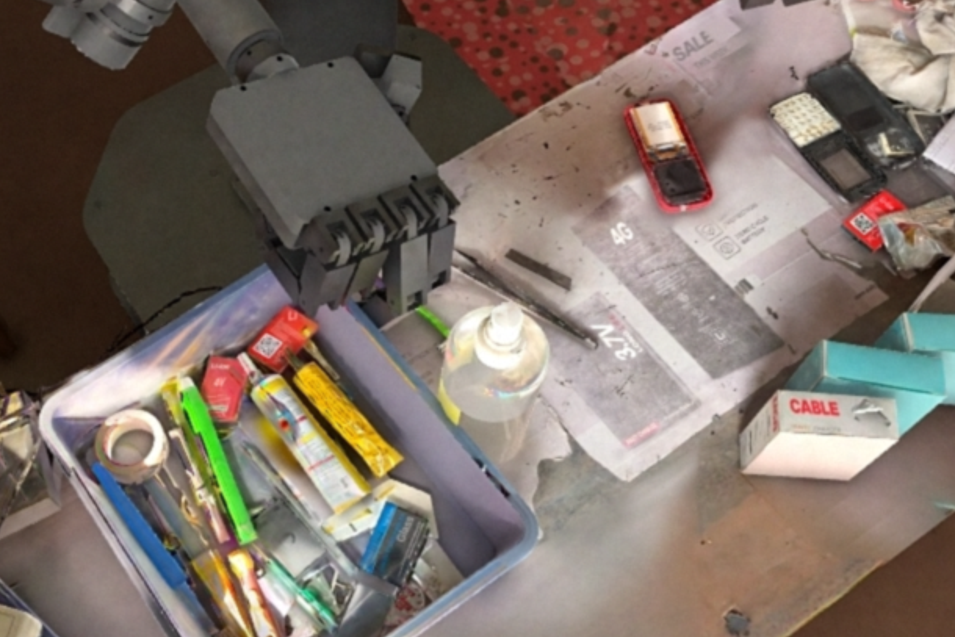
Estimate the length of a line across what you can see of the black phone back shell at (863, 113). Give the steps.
Physical size ≈ 11.4 cm
Opposite edges: (825, 69), (907, 162)
Size in pixels = √((907 - 825)² + (162 - 69)²) = 124 px
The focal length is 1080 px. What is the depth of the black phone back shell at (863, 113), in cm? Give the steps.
Distance = focal length × physical size / size in pixels = 1080 × 11.4 / 124 = 99.3 cm
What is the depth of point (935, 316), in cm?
75.6
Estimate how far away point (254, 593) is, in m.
0.759
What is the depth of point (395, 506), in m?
0.786
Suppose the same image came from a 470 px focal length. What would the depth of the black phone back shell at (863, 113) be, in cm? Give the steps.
Distance = focal length × physical size / size in pixels = 470 × 11.4 / 124 = 43.2 cm
